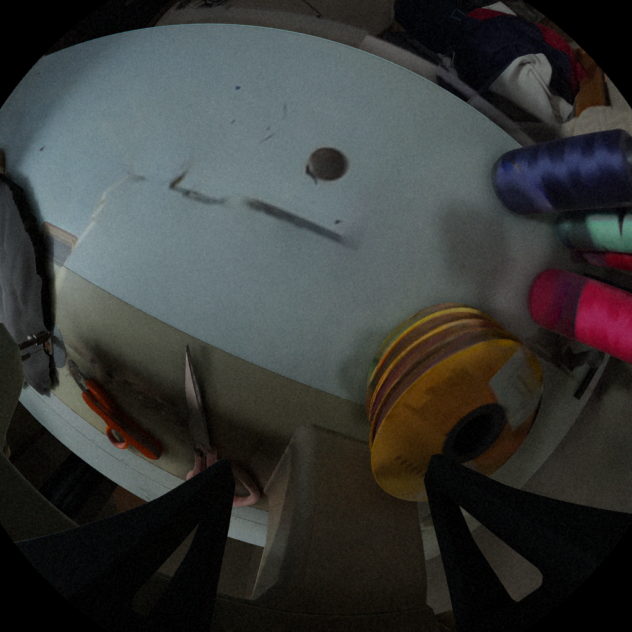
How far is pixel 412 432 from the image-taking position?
117 mm

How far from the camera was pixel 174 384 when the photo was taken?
18.4 cm

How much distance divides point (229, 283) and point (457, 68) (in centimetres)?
56.1

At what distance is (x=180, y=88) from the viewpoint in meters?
0.121

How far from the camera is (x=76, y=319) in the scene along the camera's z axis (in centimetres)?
17.0

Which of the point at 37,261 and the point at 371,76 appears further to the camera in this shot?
the point at 37,261

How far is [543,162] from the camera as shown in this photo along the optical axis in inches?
3.42

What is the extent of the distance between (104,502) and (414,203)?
753 mm

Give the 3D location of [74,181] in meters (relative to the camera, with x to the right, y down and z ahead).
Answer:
(-0.214, -0.119, 0.136)

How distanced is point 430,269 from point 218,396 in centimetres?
17.9

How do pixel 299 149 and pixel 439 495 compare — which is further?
pixel 299 149

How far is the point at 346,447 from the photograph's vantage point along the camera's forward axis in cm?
18.6

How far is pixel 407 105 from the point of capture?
127 mm

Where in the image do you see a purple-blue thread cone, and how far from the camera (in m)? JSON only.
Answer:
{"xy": [555, 187], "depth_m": 0.086}

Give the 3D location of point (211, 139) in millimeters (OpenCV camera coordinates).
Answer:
(-69, -117, 135)

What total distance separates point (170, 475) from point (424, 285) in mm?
312

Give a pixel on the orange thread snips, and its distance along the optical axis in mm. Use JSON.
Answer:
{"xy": [150, 444], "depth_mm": 193}

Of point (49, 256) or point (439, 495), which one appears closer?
point (439, 495)

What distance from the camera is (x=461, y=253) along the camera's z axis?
155 mm

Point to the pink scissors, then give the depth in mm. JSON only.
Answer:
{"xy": [194, 403], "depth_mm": 180}

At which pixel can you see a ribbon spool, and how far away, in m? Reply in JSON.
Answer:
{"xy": [413, 405], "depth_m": 0.112}

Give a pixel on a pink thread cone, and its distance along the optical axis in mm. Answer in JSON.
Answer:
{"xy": [594, 302], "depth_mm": 95}
